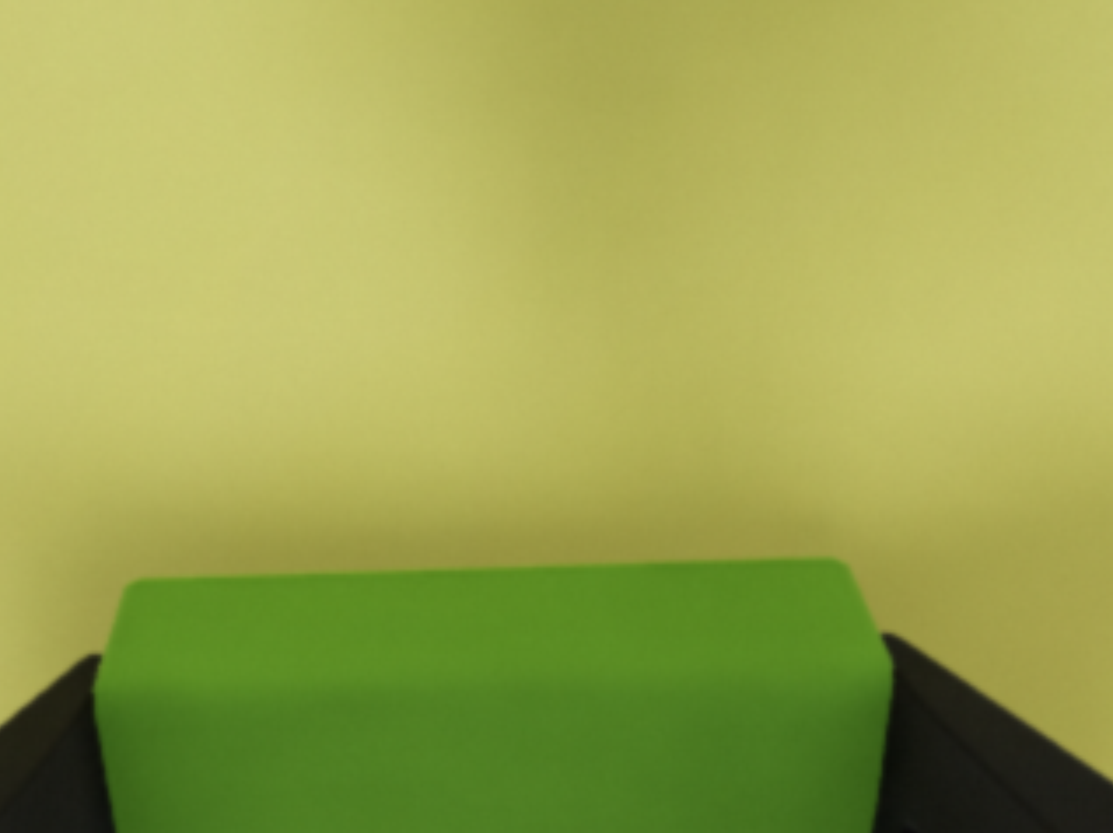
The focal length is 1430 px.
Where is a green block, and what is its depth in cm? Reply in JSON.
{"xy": [603, 719], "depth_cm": 10.2}
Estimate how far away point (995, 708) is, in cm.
9.4
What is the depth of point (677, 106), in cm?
10.5
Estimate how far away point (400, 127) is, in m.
0.106
